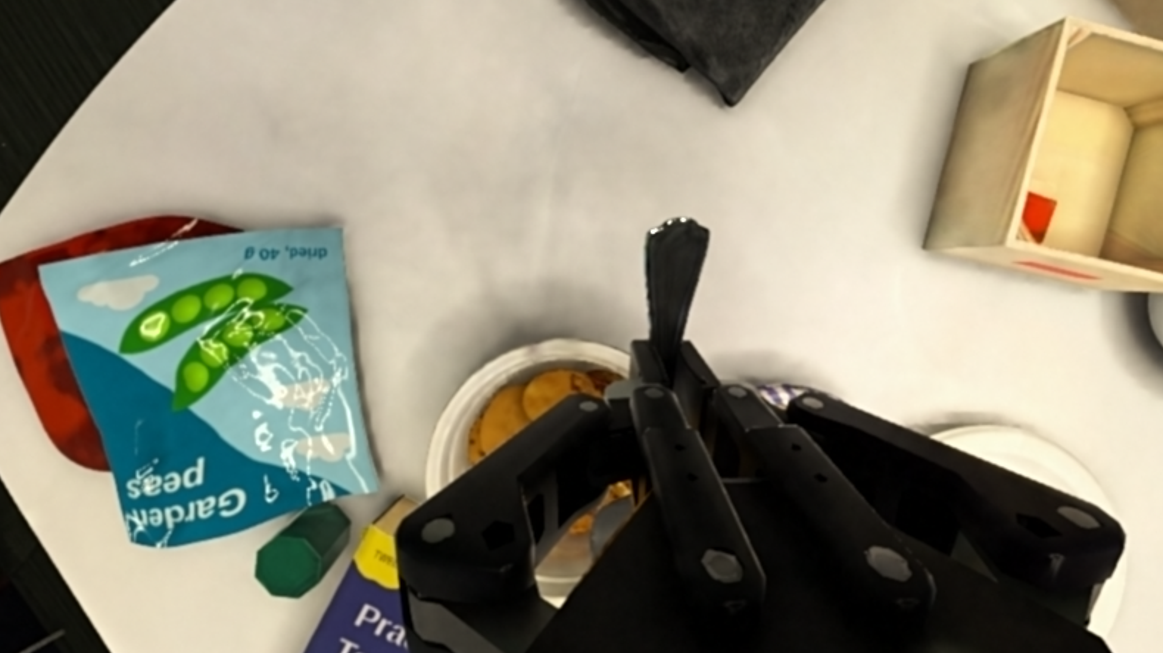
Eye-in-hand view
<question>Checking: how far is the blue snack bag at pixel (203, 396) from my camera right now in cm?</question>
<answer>25.9 centimeters</answer>
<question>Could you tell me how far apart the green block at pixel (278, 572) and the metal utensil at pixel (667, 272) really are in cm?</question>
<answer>29.6 centimeters</answer>
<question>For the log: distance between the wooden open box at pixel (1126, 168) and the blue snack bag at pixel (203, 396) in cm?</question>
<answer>61.5 centimeters</answer>
